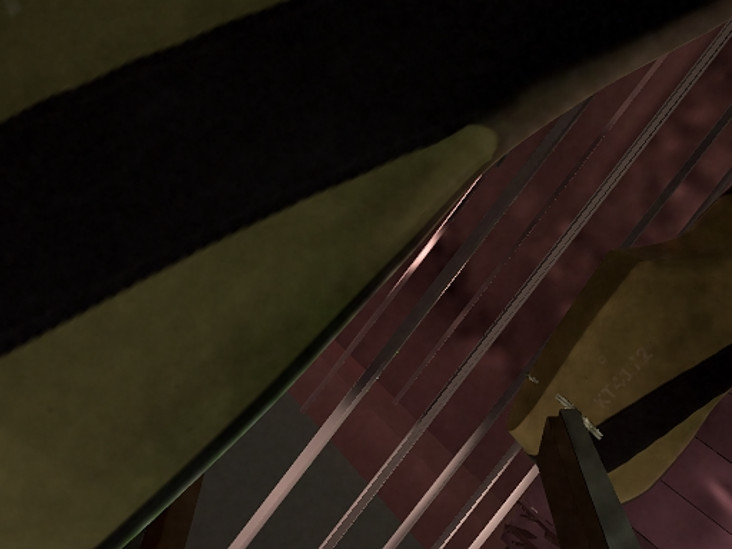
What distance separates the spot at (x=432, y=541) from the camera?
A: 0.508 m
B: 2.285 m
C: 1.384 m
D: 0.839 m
A
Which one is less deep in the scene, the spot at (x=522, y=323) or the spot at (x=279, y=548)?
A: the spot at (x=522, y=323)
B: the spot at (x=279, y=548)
B
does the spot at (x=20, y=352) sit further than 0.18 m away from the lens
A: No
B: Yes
A
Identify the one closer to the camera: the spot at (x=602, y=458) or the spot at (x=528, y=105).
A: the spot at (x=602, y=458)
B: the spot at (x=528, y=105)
B
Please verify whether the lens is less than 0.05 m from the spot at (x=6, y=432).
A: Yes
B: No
B
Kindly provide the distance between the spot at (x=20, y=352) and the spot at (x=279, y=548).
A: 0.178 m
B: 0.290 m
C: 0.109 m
B
